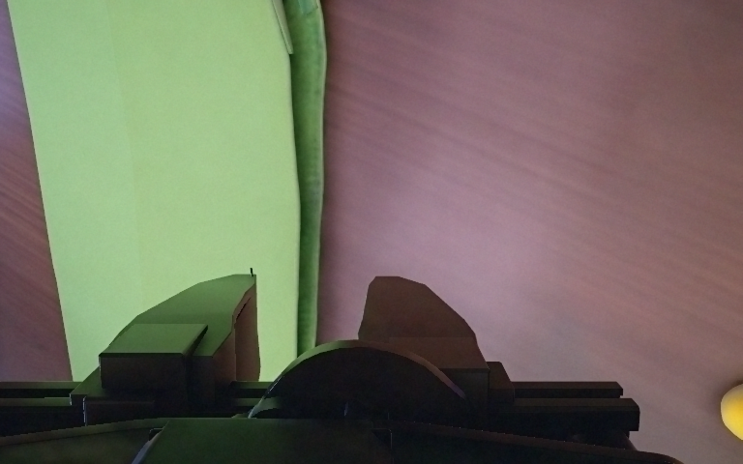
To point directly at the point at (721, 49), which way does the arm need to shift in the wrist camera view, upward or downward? up
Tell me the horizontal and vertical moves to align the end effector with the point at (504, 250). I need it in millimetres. right by 50, up by 5
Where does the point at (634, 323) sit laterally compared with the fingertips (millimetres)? right by 82
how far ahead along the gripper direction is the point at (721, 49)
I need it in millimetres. 21
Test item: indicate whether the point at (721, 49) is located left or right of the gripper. right
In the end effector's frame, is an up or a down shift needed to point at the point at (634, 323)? down
